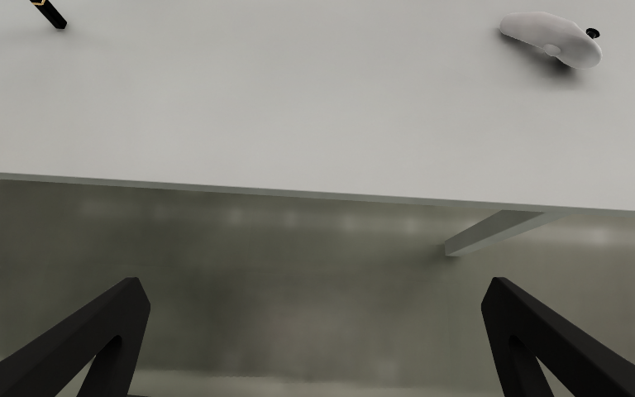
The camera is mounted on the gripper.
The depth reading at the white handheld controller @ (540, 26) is 0.42 meters.
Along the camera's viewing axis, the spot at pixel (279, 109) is 0.44 meters out.
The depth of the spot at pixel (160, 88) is 0.45 meters.
